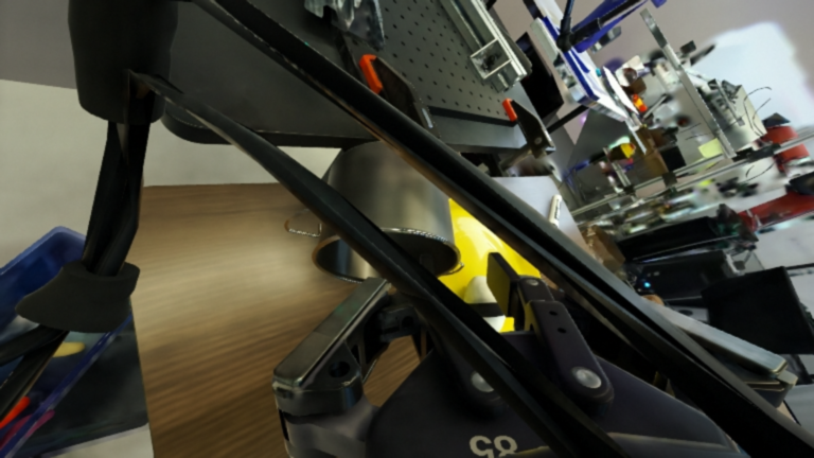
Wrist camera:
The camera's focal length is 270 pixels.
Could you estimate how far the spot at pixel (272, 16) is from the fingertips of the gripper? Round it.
25 cm
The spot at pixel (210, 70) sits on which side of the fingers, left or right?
Left
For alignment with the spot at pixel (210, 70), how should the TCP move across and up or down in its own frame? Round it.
16 cm left / 12 cm up
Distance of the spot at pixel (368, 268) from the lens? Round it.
22 cm
